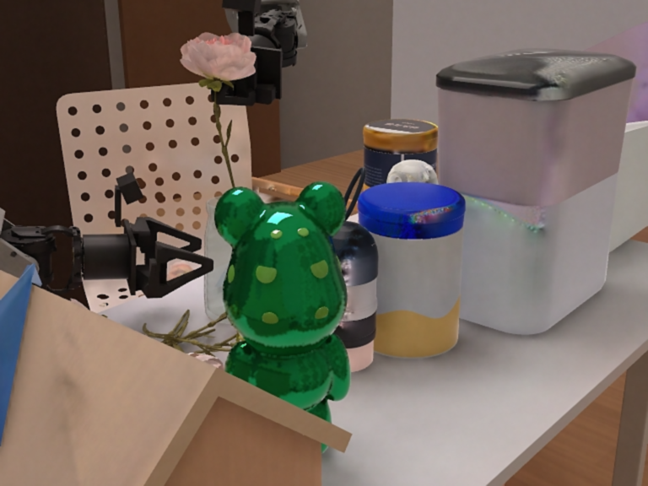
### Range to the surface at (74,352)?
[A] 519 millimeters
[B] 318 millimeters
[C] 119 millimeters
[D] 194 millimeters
[A]

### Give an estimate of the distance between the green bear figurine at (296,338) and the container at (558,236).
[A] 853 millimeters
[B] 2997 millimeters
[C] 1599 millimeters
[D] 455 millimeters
[D]

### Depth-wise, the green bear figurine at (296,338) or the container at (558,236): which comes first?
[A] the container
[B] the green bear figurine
[B]

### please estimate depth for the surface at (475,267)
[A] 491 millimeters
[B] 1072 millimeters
[B]

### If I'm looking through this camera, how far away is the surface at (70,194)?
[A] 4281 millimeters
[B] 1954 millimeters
[B]

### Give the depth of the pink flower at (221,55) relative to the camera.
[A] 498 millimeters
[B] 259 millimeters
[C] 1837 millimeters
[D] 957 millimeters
[D]

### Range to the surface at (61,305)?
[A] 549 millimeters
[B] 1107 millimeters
[A]

